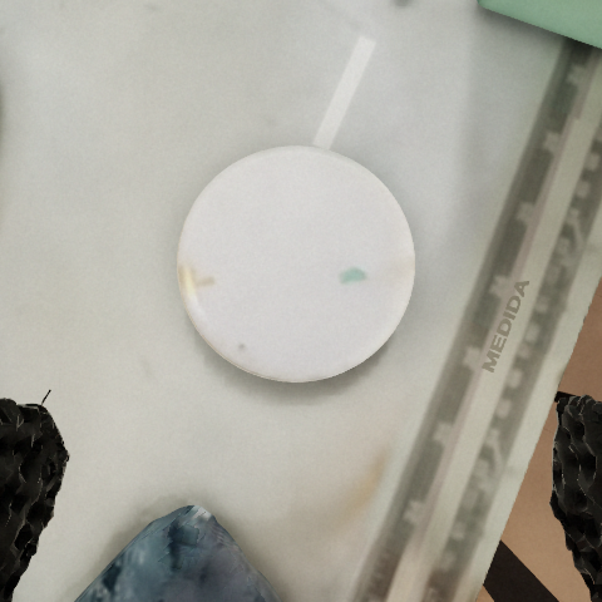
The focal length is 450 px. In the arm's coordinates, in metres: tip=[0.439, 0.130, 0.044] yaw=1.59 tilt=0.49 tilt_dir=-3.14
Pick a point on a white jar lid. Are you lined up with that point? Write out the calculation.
White jar lid: pixel (290, 240)
Going straight down, the gripper lands at: (303, 387)
Error right in the image ≈ -0.004 m
Error up in the image ≈ 0.043 m
Image right, in the arm's axes = (cos(yaw), sin(yaw)) = (cos(1.59), sin(1.59)) = (-0.019, 1.000)
Image up, in the arm's axes = (-sin(yaw), cos(yaw)) = (-1.000, -0.019)
Move = error right × image right + error up × image up = -0.004 × (-0.019, 1.000) + 0.043 × (-1.000, -0.019) = (-0.043, -0.005) m
New position = tip + move = (0.439, 0.130) + (-0.043, -0.005) = (0.396, 0.125) m
Distance to move = √((-0.043)² + (-0.005)²) = 0.043 m
Lined up (within 0.02 m)? 0.043 ≥ 0.02, so no
